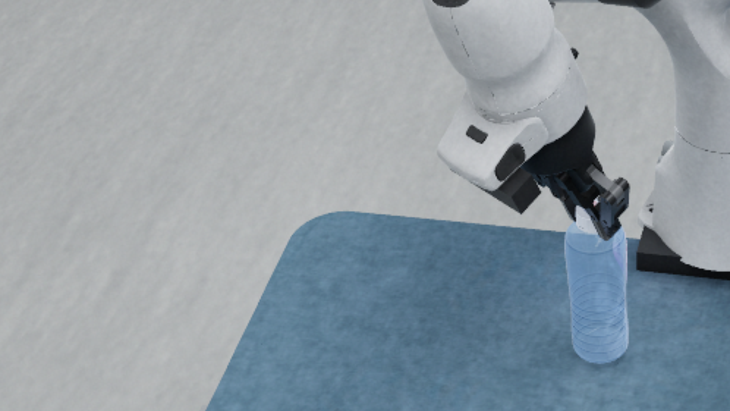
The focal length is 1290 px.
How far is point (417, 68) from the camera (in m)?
3.102
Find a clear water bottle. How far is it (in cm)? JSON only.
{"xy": [603, 297], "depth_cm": 123.2}
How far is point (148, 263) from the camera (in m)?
2.693
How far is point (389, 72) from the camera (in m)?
3.102
